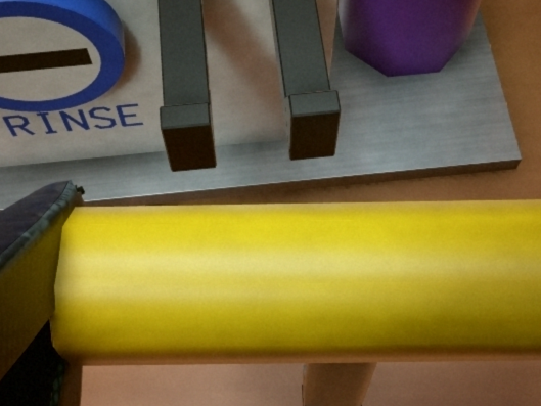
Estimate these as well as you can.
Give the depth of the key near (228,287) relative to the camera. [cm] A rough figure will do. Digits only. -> 8
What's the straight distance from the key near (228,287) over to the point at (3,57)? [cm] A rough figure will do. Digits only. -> 11
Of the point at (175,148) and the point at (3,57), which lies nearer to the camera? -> point at (175,148)
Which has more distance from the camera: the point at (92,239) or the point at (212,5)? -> point at (212,5)
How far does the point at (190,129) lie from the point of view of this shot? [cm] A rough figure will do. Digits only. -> 13
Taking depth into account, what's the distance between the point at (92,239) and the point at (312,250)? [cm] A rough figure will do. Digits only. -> 2
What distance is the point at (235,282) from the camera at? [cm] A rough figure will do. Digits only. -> 8
